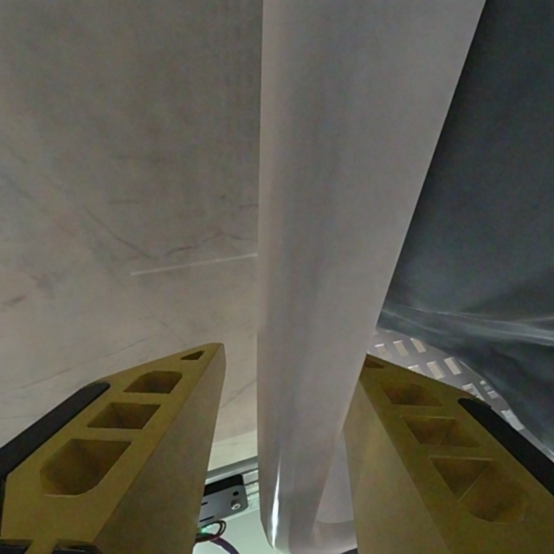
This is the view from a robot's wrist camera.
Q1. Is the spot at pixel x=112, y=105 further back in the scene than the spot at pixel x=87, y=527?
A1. yep

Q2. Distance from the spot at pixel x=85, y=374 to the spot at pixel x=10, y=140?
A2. about 0.120 m

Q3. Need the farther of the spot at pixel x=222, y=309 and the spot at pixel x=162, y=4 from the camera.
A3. the spot at pixel x=222, y=309

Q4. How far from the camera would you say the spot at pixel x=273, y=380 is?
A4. about 0.032 m

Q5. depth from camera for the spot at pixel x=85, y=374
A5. about 0.154 m

